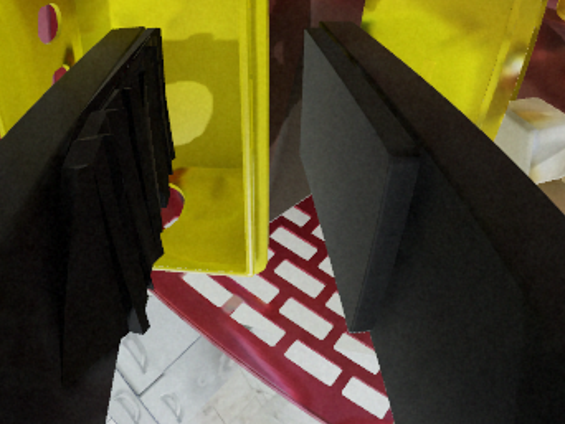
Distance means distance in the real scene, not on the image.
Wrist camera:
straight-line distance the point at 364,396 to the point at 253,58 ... 197.1 cm
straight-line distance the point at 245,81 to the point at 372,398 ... 194.9 cm
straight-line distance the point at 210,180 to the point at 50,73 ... 5.6 cm
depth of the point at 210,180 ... 12.6 cm
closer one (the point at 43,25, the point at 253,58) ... the point at 253,58
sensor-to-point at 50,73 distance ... 9.1 cm
